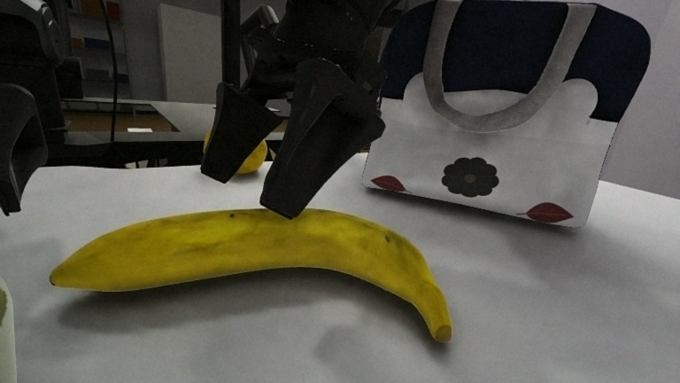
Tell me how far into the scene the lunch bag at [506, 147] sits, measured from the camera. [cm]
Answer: ~30.0 cm
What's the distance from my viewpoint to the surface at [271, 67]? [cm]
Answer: ~20.6 cm
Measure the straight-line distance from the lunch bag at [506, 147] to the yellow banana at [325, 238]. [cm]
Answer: ~22.5 cm
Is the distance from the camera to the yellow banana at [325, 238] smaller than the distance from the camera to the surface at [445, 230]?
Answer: yes
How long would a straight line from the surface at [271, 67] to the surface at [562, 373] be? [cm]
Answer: ~23.8 cm
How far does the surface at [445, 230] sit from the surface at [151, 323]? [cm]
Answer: ~23.6 cm
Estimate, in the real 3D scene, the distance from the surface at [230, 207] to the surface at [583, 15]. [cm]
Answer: ~33.9 cm
